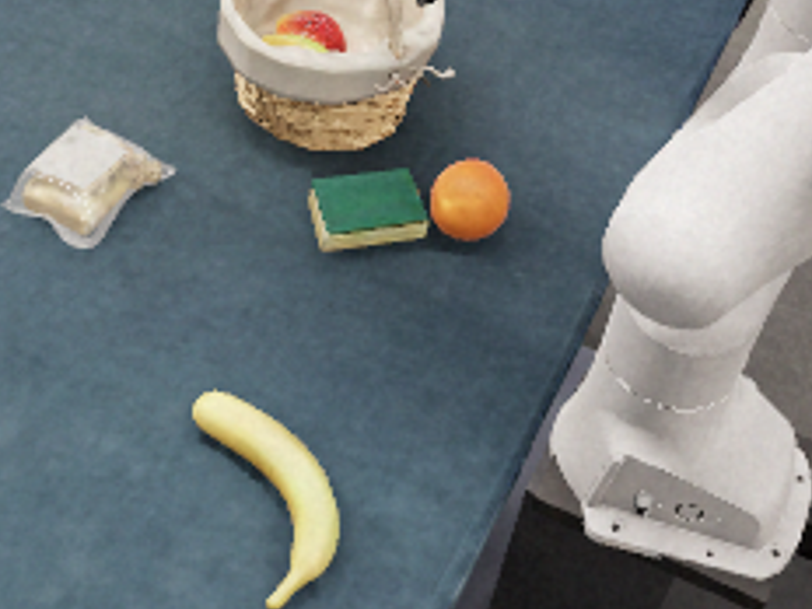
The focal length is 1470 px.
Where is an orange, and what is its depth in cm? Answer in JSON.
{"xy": [463, 211], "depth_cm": 135.3}
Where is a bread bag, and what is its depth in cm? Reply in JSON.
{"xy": [75, 190], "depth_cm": 129.6}
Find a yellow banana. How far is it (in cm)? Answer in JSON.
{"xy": [281, 460], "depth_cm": 115.5}
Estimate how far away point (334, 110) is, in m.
1.392
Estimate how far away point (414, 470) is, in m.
1.210
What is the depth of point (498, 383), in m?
1.290
